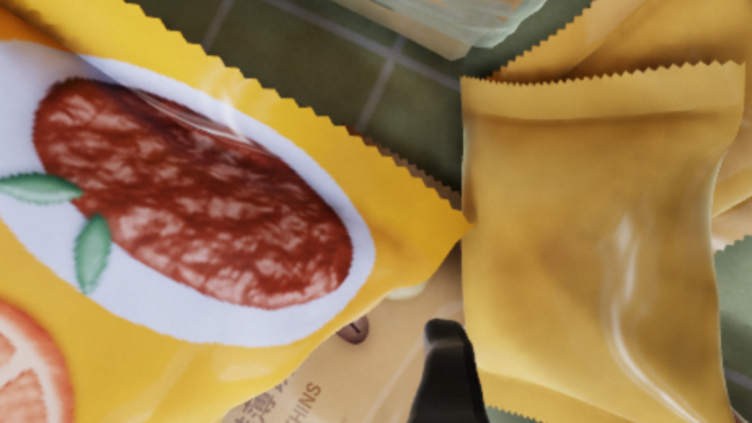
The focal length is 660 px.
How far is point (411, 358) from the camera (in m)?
0.159
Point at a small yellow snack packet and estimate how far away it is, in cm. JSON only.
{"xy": [591, 229], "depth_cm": 12.1}
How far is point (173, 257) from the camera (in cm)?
10.7
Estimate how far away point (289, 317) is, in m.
0.119
